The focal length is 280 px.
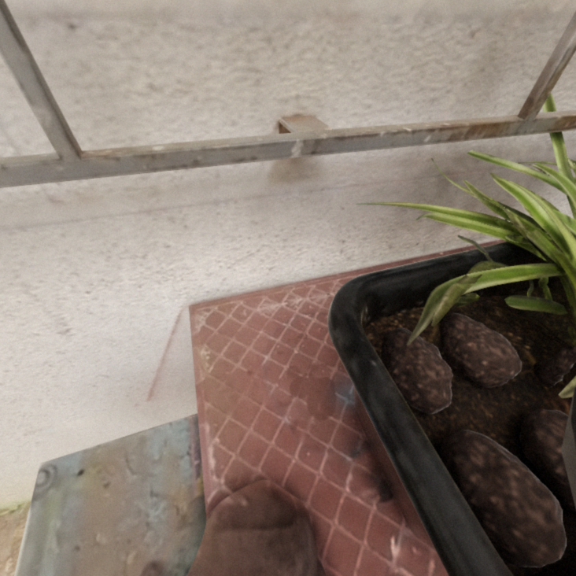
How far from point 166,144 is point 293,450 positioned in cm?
25.8

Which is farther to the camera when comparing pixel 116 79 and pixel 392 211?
pixel 392 211

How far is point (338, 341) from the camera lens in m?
0.16

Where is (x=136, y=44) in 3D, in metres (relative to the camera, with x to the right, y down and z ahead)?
(-0.099, -0.160, 0.177)

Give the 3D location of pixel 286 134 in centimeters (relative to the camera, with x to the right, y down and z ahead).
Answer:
(-0.1, -10.3, 18.4)

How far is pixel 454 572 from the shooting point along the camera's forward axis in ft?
0.34

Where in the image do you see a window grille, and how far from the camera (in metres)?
[225, 151], 0.174 metres

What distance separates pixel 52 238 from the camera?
258 mm

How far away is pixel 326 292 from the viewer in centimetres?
36.5

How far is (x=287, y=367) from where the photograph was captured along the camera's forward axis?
297mm

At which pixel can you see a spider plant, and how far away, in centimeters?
(575, 296), 18.1 centimeters

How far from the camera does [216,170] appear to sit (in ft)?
0.82

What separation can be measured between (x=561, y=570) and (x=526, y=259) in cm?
18.7

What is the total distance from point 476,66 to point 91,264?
1.362ft

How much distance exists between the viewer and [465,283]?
178 mm

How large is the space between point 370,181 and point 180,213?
20.6 cm

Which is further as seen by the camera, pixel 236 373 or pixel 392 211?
pixel 392 211

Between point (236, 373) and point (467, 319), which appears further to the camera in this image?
point (236, 373)

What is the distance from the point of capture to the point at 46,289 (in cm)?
29.8
